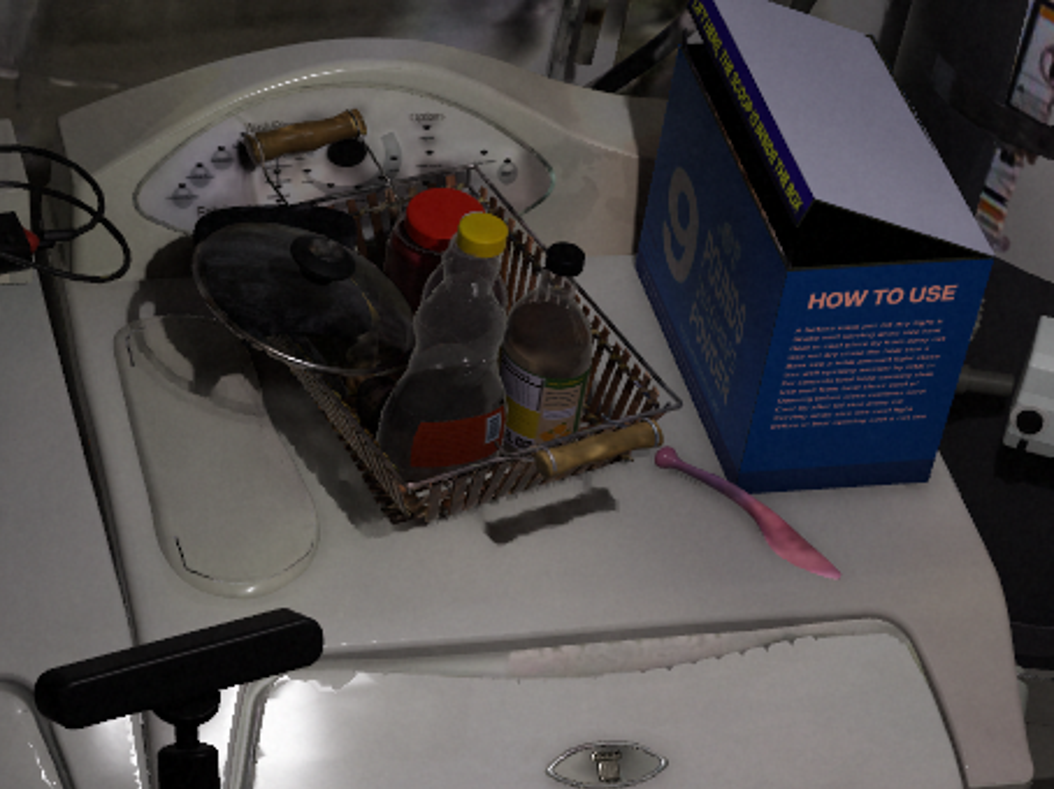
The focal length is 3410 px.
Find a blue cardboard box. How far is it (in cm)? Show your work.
Location: (843, 346)
Edge pixels: (768, 491), (860, 32)
Size in the image = √((860 − 768)² + (491 − 32)²) = 468 px
Physical size ≈ 38.1 cm
Distance = focal length × physical size / size in the image = 3410 × 38.1 / 468 = 277.6 cm
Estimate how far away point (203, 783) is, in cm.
194.0
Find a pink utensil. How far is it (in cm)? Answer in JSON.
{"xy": [813, 562], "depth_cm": 265.5}
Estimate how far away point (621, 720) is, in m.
2.586
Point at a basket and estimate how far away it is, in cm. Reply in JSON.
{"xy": [632, 428], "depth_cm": 254.7}
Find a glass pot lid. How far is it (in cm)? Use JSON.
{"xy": [314, 326], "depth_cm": 263.5}
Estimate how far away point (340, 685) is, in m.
2.560
